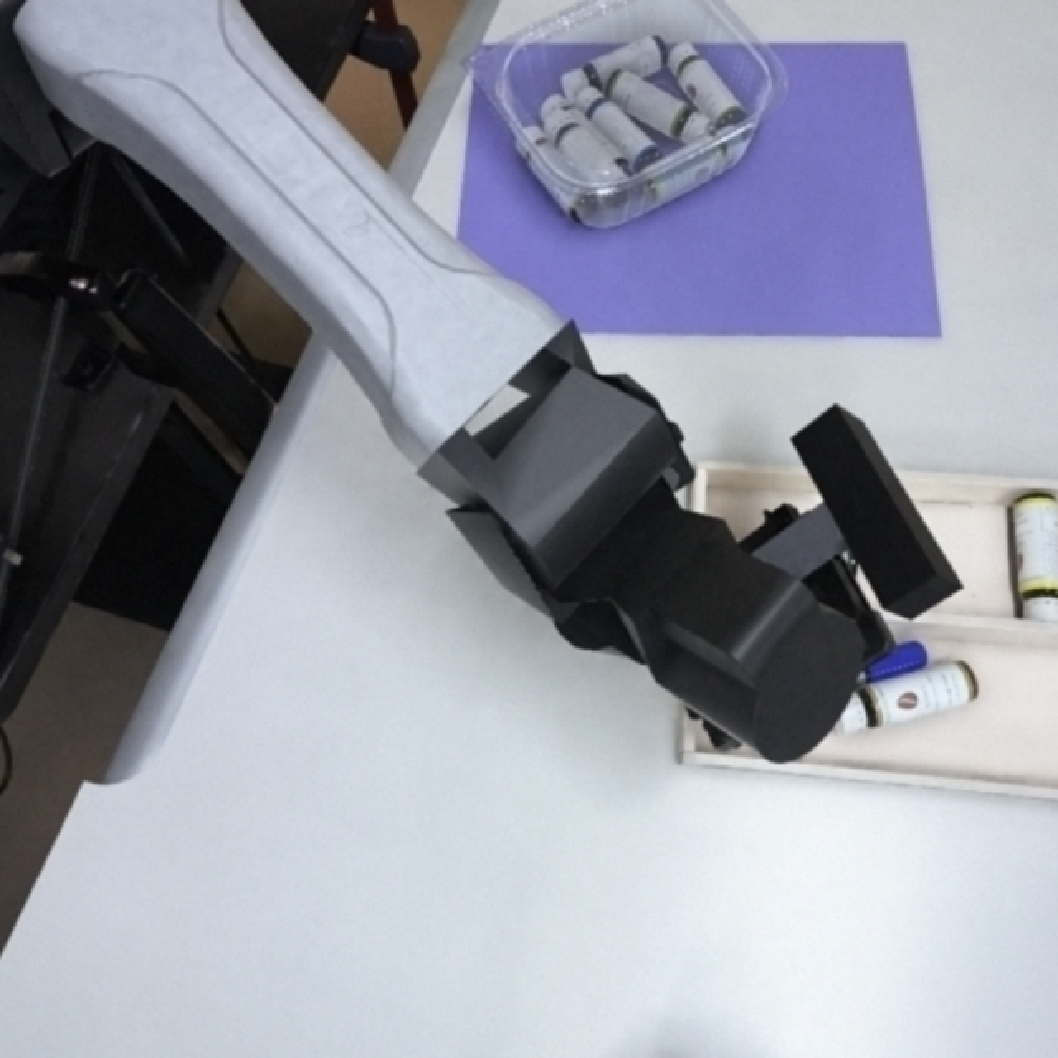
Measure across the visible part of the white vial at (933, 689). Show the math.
True span ≈ 6.4 cm
Edge pixels: (864, 708), (975, 678)
Span in the image = √((975 - 864)² + (708 - 678)²) = 115 px
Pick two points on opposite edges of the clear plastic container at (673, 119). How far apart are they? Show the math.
True span ≈ 18.6 cm
Edge pixels: (522, 150), (758, 32)
Span in the image = √((758 - 522)² + (150 - 32)²) = 264 px
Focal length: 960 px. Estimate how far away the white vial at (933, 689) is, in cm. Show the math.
Depth = focal length · true span / span in the image = 960 · 6.4 / 115 = 53.4 cm
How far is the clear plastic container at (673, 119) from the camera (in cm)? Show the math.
Depth = focal length · true span / span in the image = 960 · 18.6 / 264 = 67.6 cm
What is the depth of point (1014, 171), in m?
0.69
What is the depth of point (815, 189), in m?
0.69
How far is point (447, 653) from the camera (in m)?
0.57
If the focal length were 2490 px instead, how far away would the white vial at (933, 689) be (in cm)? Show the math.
Depth = focal length · true span / span in the image = 2490 · 6.4 / 115 = 138.6 cm
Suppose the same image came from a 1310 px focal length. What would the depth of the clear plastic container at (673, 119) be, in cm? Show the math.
Depth = focal length · true span / span in the image = 1310 · 18.6 / 264 = 92.3 cm
